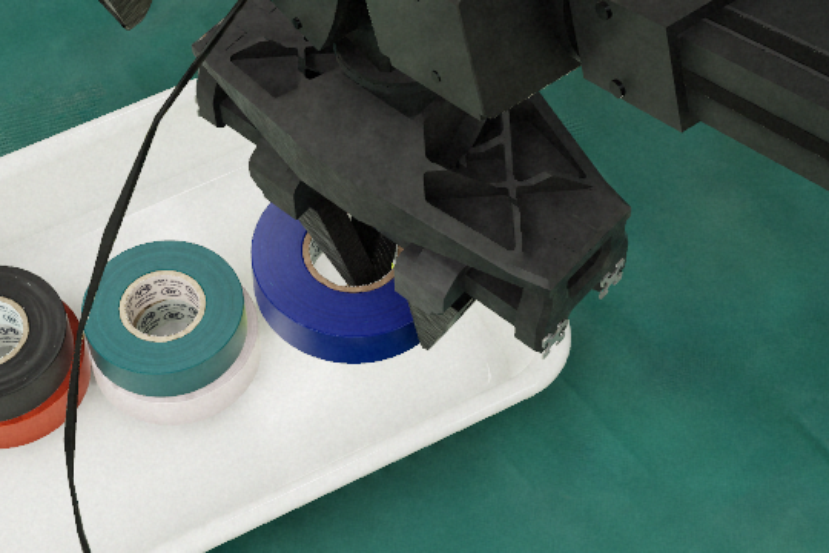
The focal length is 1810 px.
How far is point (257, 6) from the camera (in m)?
0.60
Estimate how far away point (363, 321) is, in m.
0.64
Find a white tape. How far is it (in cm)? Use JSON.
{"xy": [180, 404], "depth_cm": 77.9}
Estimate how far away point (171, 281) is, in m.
0.80
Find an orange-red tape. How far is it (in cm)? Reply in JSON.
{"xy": [37, 423], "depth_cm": 78.0}
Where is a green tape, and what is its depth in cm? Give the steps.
Position in the image: (163, 263)
Edges: (143, 396), (195, 244)
Apparent size = sqrt((195 - 143)^2 + (396 - 244)^2) = 161 px
True size: about 7.2 cm
Distance from the camera = focal length * true size / apparent size = 1810 * 7.2 / 161 = 80.9 cm
